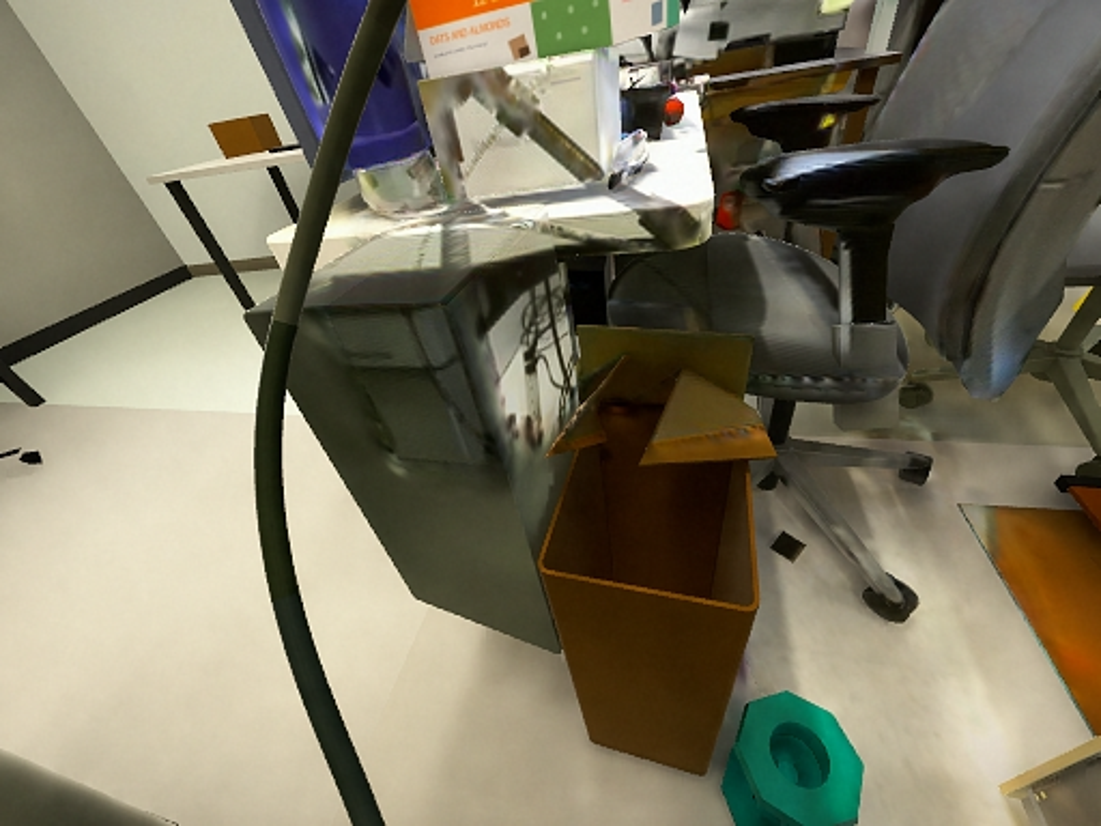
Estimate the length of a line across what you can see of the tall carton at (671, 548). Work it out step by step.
Physical size ≈ 19.3 cm
Endpoints: (546, 534), (756, 558)
Size in pixels = √((756 − 546)² + (558 − 534)²) = 211 px
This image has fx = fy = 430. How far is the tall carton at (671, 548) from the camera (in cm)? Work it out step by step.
Distance from the camera = focal length × physical size / size in pixels = 430 × 19.3 / 211 = 39.3 cm
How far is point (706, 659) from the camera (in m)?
0.412
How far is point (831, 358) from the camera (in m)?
0.653
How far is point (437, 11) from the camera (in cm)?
51.9
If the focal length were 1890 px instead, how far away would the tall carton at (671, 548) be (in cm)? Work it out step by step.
Distance from the camera = focal length × physical size / size in pixels = 1890 × 19.3 / 211 = 172.9 cm
